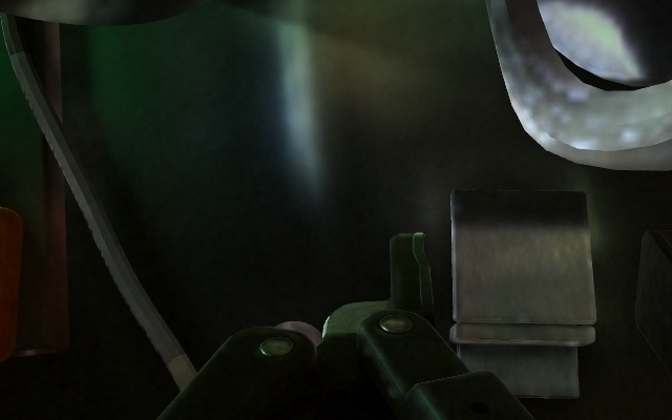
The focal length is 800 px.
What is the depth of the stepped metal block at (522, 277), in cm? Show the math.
Real span ≈ 4.9 cm
Endpoints: (522, 397), (523, 190)
Span in pixels = √((523 - 522)² + (397 - 190)²) = 207 px
Depth = focal length × real span / span in pixels = 800 × 4.9 / 207 = 18.9 cm
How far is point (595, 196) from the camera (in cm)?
20.2
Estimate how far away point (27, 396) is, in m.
0.196
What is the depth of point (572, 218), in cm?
18.8
